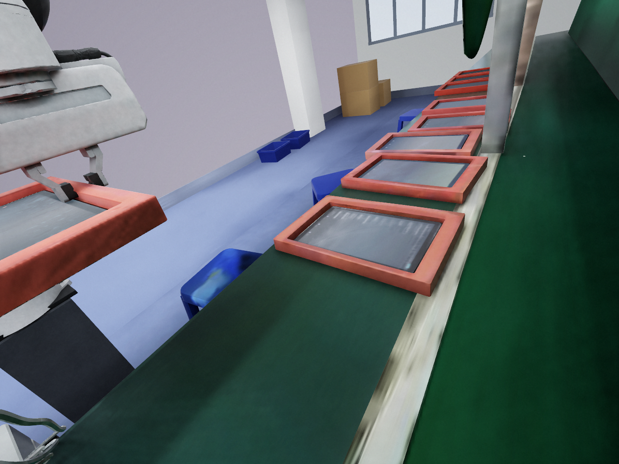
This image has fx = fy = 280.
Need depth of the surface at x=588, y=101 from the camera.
98.0 cm.
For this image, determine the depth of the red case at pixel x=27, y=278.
18.6 cm.
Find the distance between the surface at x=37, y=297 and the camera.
54.3 cm.
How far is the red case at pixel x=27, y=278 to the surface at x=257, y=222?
213.2 cm.
